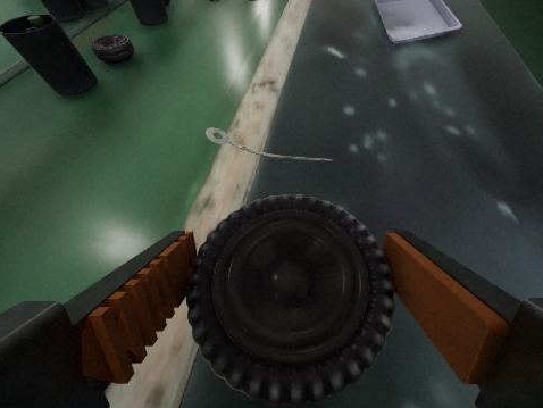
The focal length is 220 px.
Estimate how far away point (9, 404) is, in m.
0.025
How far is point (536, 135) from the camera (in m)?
0.235
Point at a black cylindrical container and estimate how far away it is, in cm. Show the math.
Location: (66, 75)
Edge pixels: (33, 69), (68, 36)
Apparent span = sqrt((68 - 33)**2 + (69 - 36)**2) = 48 px
Physical span ~ 6.3 cm
Depth = focal length * physical span / apparent span = 220 * 6.3 / 48 = 28.9 cm
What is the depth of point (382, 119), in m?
0.250
